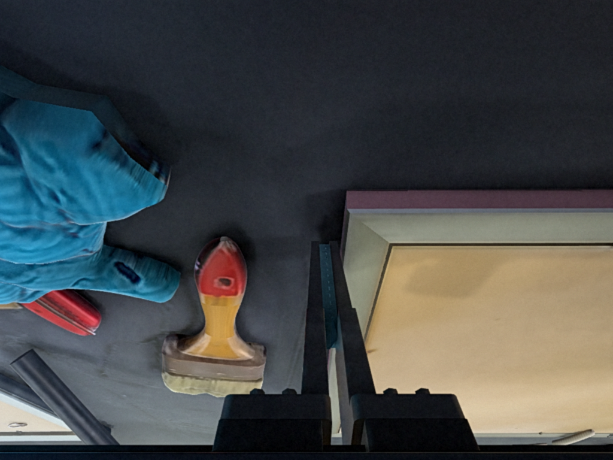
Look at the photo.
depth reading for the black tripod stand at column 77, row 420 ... 0.26 m
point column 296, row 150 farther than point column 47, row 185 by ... 0.03 m
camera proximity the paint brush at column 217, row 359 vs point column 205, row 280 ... Point column 205, row 280
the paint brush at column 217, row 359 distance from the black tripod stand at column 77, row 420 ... 0.13 m
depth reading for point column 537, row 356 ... 0.23 m
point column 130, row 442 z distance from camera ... 0.53 m
